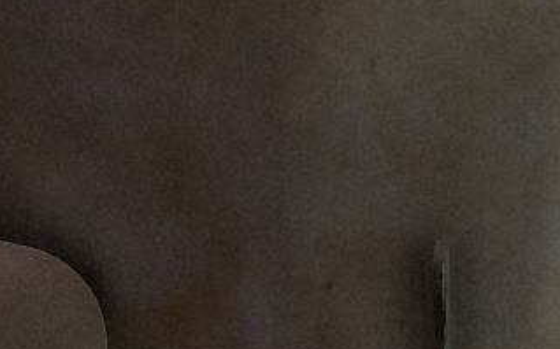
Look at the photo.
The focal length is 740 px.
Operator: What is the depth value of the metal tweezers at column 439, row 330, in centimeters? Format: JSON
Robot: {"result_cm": 15.6}
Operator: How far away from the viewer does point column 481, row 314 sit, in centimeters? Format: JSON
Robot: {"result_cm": 16.3}
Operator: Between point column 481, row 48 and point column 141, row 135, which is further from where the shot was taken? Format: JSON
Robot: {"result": "point column 141, row 135"}
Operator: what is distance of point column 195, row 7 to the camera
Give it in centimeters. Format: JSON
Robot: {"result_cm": 16.7}
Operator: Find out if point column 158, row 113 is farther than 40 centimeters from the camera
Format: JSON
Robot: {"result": false}
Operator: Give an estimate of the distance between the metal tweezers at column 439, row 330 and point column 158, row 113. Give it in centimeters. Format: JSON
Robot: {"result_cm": 8.1}
